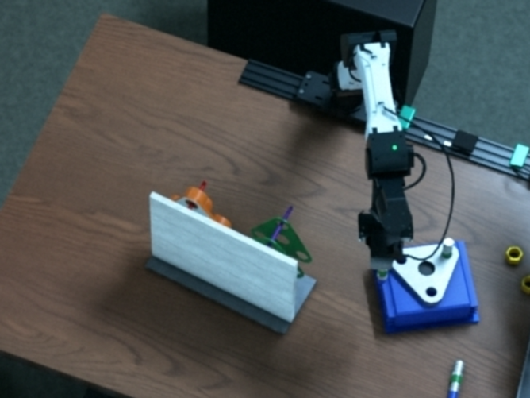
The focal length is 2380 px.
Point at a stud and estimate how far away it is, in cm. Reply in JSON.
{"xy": [458, 365], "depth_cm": 457.1}
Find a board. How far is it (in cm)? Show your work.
Pixel: (206, 267)
Edge pixels: (150, 225), (304, 302)
Size in the image = √((304 - 150)² + (302 - 225)²) = 172 px
Real size ≈ 33.8 cm
Depth = focal length × real size / size in the image = 2380 × 33.8 / 172 = 467.7 cm
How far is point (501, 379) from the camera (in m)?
4.580
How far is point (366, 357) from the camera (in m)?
4.594
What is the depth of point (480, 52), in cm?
585.3
